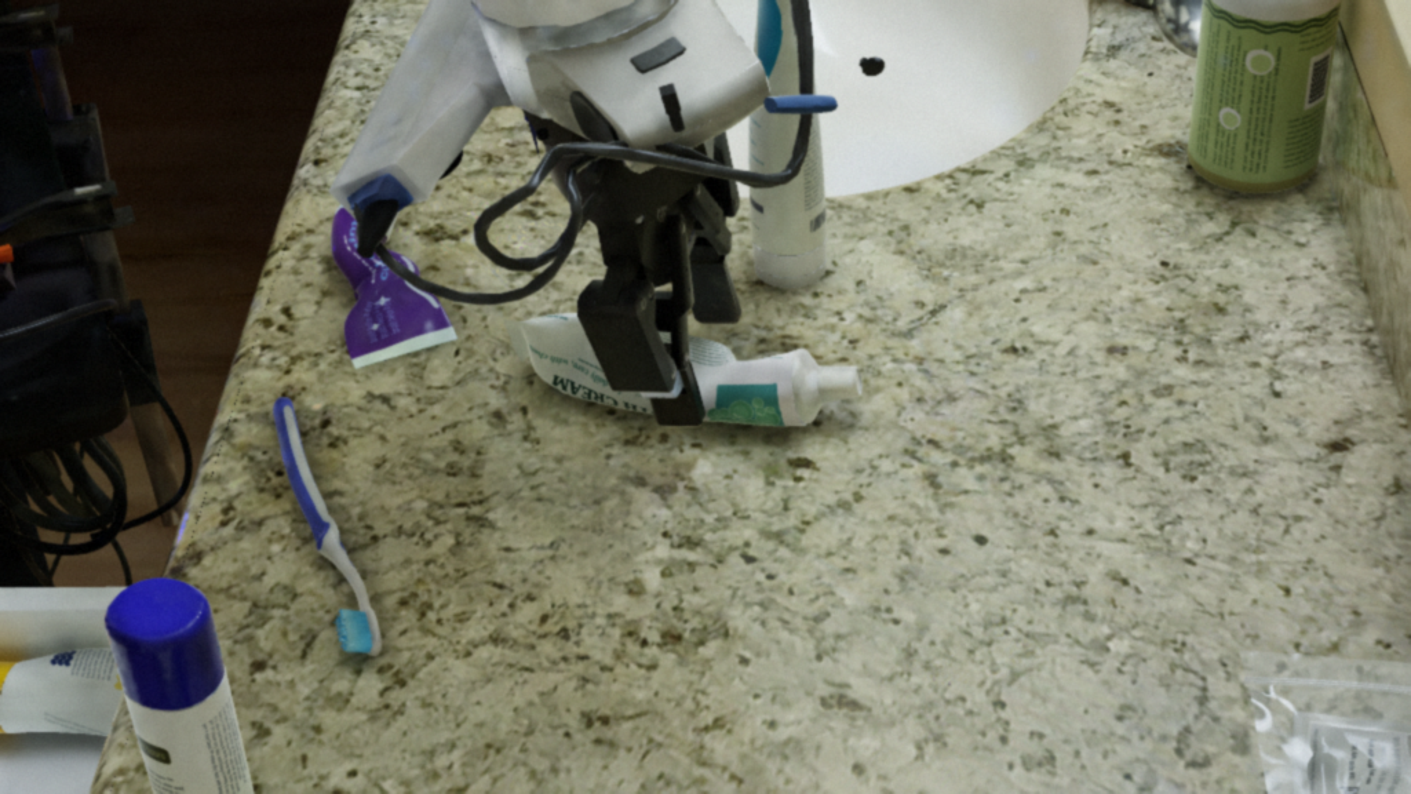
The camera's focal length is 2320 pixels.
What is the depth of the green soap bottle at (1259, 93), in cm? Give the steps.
Physical span ≈ 6.6 cm
Opposite edges: (1193, 86), (1326, 100)
Span in the image = √((1326 − 1193)² + (100 − 86)²) = 134 px
Distance from the camera = focal length × physical span ÷ span in the image = 2320 × 6.6 ÷ 134 = 114.3 cm
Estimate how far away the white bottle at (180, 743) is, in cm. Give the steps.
Physical span ≈ 3.5 cm
Opposite edges: (142, 753), (239, 730)
Span in the image = √((239 − 142)² + (753 − 730)²) = 100 px
Distance from the camera = focal length × physical span ÷ span in the image = 2320 × 3.5 ÷ 100 = 81.2 cm
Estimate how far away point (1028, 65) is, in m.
1.522
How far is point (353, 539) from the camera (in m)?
1.015
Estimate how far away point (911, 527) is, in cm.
100.4
